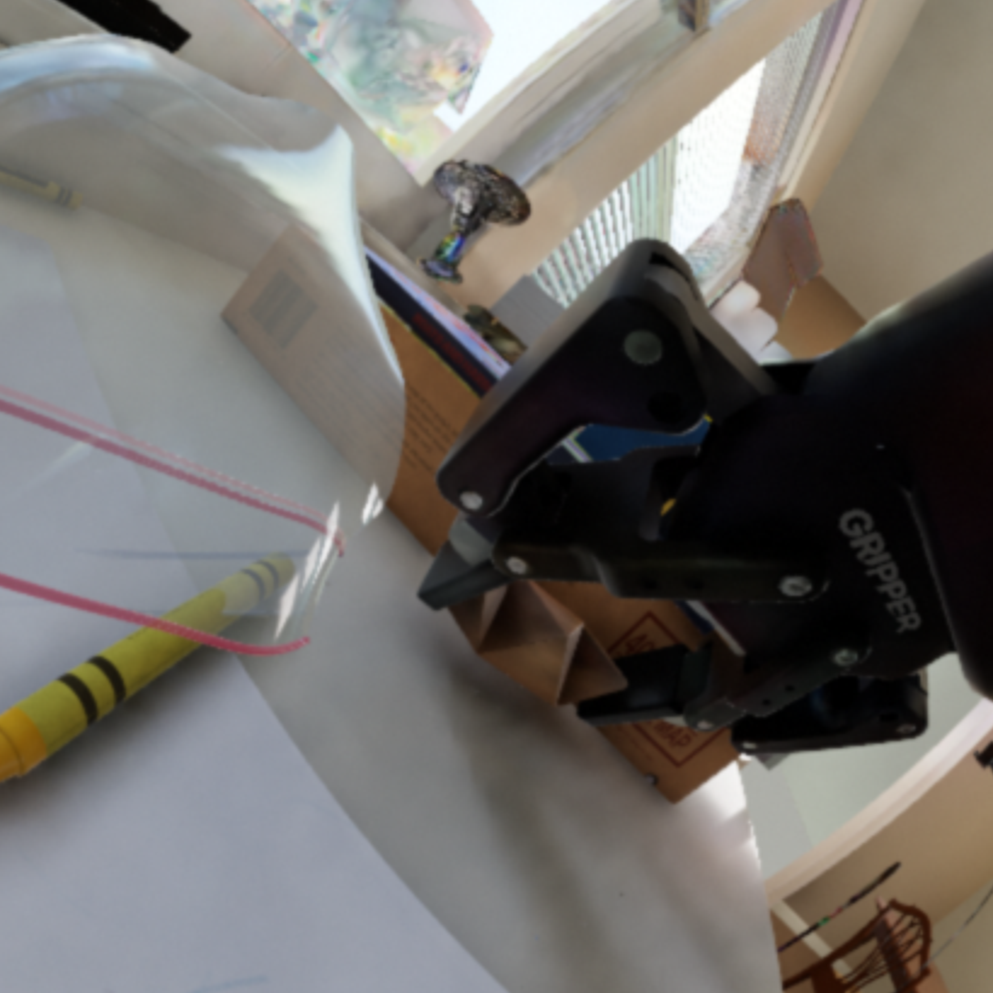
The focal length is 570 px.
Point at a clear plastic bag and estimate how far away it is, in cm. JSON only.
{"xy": [71, 357], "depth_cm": 5.4}
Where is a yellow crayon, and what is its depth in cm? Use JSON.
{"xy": [161, 650], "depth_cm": 7.9}
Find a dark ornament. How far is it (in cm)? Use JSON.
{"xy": [468, 221], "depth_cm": 43.9}
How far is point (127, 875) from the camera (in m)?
0.053
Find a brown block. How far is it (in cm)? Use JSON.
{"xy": [538, 621], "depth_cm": 15.8}
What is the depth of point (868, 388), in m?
0.068
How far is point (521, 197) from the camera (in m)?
0.430
